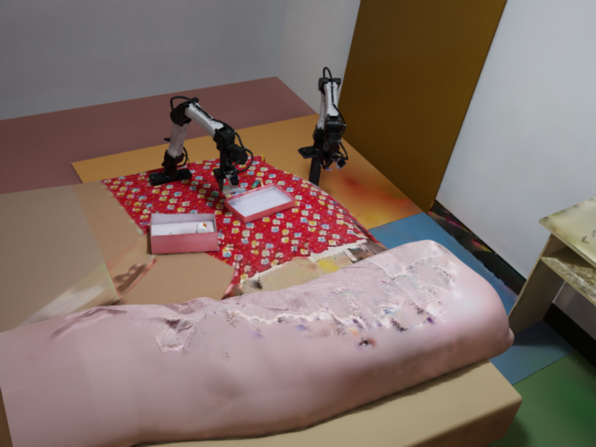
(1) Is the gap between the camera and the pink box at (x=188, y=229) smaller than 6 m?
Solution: yes
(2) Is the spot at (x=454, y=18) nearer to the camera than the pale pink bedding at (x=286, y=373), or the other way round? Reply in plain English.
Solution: The pale pink bedding at (x=286, y=373), by the look of it.
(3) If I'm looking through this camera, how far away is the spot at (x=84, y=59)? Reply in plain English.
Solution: It's roughly 4.22 m from the lens.
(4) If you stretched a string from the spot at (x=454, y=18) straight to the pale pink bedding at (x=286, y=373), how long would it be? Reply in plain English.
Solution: roughly 2.24 m
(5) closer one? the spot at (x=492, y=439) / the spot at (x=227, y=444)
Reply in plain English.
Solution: The spot at (x=227, y=444), it seems.
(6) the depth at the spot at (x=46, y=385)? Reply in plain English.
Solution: About 2.01 m from the camera.
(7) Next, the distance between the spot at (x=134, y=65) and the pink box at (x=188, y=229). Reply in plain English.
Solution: 2.00 m
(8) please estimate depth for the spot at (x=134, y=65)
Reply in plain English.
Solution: Around 4.44 m.
